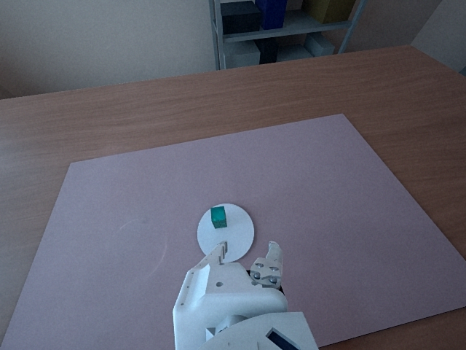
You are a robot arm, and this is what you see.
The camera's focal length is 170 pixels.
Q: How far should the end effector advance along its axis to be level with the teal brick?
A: 1.7 inches.
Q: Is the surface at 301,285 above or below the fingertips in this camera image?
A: Below.
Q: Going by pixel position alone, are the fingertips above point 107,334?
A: Yes.
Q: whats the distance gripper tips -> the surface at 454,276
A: 11.8 inches.
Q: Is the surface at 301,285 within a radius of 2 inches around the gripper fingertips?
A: No.
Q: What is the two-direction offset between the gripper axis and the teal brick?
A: 1.2 inches to the left, 0.5 inches up.
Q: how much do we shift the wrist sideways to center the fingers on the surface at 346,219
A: 6.9 inches to the right.
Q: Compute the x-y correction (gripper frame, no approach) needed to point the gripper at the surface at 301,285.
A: 3.3 inches to the right, 2.9 inches down.
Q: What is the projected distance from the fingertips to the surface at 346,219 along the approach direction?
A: 3.1 inches.
